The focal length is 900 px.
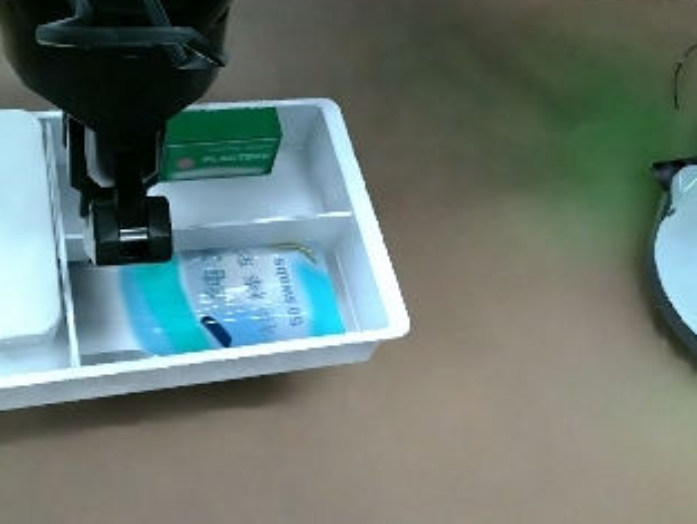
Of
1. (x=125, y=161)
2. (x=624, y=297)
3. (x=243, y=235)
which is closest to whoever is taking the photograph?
(x=125, y=161)

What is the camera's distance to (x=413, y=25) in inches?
27.62

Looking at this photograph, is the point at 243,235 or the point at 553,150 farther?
the point at 553,150

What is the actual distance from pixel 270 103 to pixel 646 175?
331 millimetres

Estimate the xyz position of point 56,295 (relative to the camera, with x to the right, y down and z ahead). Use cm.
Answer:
(-12.6, 1.4, 38.3)

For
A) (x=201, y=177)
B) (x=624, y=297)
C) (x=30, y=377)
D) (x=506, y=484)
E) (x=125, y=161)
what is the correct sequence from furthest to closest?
(x=624, y=297), (x=506, y=484), (x=201, y=177), (x=30, y=377), (x=125, y=161)

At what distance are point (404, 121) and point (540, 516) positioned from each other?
28.5 cm

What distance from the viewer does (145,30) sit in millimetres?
176

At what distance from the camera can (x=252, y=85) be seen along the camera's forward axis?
0.628 metres

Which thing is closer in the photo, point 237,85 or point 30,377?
point 30,377

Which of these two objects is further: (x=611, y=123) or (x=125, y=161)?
(x=611, y=123)

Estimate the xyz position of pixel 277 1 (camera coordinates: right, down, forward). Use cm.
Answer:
(-5.4, -19.8, 68.1)

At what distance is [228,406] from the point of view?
49.4cm

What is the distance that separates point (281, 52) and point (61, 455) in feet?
1.097

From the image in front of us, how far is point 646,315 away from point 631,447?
0.098 meters

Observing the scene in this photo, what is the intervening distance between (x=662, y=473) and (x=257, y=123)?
31.2cm

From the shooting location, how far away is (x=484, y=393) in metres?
0.539

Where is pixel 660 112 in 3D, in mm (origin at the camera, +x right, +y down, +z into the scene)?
(241, -116, 713)

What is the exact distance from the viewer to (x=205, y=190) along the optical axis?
1.534ft

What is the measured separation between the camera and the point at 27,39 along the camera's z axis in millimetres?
268

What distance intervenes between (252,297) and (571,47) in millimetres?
428

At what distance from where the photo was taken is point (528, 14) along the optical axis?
742 millimetres

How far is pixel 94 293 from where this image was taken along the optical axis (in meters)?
0.407
